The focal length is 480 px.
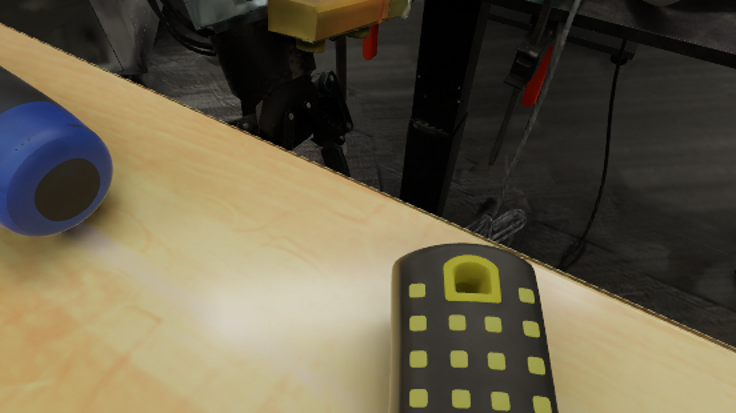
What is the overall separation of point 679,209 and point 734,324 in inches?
12.04

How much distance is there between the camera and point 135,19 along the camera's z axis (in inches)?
49.78

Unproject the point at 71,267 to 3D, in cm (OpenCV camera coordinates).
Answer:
(-7.9, 1.6, 12.3)

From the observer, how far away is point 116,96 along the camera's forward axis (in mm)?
164

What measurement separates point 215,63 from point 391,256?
159.1 cm

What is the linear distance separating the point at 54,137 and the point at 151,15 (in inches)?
58.93

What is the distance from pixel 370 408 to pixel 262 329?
0.03 meters

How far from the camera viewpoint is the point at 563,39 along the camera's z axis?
46.6 centimetres

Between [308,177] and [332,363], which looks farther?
[308,177]

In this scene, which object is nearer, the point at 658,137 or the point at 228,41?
the point at 228,41

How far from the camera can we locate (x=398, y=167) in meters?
1.31

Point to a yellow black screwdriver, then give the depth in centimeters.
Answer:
[468,320], 8.5 centimeters

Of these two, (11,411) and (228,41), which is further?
(228,41)

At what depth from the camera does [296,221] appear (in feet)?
0.44

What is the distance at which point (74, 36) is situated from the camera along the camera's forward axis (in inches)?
47.03

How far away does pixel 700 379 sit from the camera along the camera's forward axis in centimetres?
11.1

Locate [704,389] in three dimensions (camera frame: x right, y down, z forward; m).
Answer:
(0.075, 0.041, 0.109)

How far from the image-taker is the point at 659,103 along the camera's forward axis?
148.4 cm
